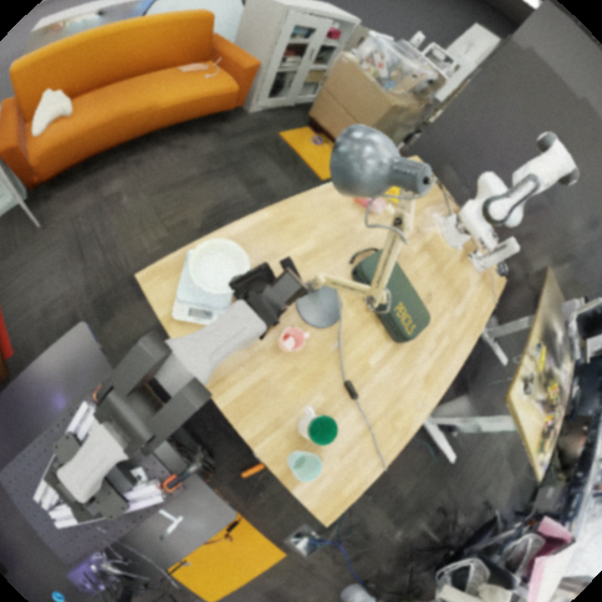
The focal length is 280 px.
Q: For my depth test, please say which of the desk lamp at (377, 167) and the white mug at (320, 433) is the farther object.
A: the white mug
Q: What's the depth to the turquoise cup at (310, 462)?
A: approximately 63.8 centimetres
Q: Is the pink cup at (292, 340) less than 120 centimetres from the camera? True or false?
A: true
Q: Tell me the distance between the camera and the white bowl at (204, 269).
A: approximately 70.4 centimetres
